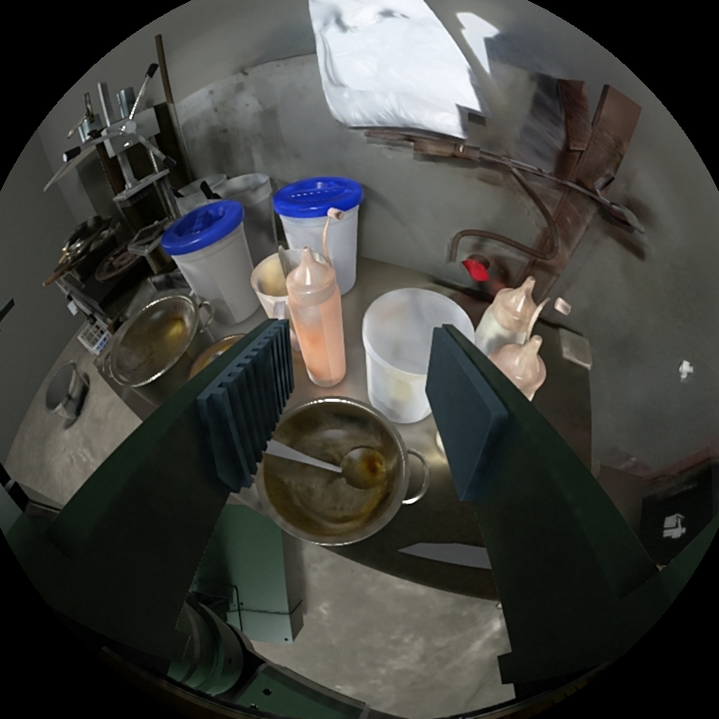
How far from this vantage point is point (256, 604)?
58.6 centimetres

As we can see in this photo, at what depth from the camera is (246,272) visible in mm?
527

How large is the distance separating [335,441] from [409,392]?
0.153 meters

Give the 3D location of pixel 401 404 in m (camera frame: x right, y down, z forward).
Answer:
(0.061, 0.066, 0.391)

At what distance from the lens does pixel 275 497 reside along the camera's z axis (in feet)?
1.103

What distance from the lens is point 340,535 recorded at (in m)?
0.300

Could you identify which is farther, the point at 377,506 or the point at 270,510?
the point at 377,506

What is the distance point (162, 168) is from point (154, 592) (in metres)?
0.749

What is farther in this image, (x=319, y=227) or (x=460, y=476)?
(x=319, y=227)

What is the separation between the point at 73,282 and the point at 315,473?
4.286 feet

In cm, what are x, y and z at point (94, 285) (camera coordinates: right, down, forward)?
(-96.9, -27.2, 63.5)

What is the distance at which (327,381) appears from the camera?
0.478 metres

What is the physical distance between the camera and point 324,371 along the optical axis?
0.450m

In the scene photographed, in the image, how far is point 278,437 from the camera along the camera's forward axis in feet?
1.246

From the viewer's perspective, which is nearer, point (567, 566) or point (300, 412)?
point (567, 566)

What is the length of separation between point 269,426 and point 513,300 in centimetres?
31.9

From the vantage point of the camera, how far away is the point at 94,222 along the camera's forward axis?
718 millimetres
